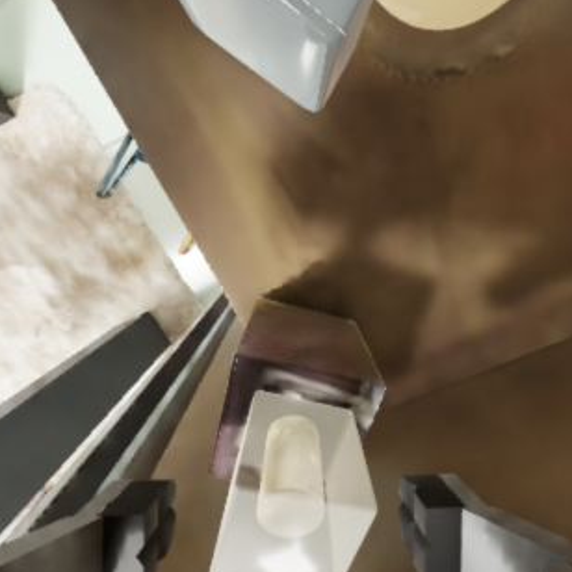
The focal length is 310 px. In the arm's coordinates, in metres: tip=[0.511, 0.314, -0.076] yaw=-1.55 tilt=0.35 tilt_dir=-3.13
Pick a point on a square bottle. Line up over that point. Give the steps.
Square bottle: at (311, 344)
Spot straight below the gripper: (291, 439)
Gap right in the image: about 0.007 m
Gap up in the image: about 0.027 m
Image right, in the arm's axes = (cos(yaw), sin(yaw)) = (cos(-1.55), sin(-1.55)) = (0.021, -1.000)
Image up, in the arm's axes = (-sin(yaw), cos(yaw)) = (1.000, 0.021)
Move = gap right * image right + gap up * image up = 0.007 * (0.021, -1.000) + 0.027 * (1.000, 0.021) = (0.027, -0.006) m
Target = tip + move = (0.511, 0.314) + (0.027, -0.006) = (0.538, 0.308) m
Length of the move = sqrt(0.027^2 + (-0.006)^2) = 0.028 m
Lined up to begin with (within 0.02 m)? 0.028 >= 0.02, so no
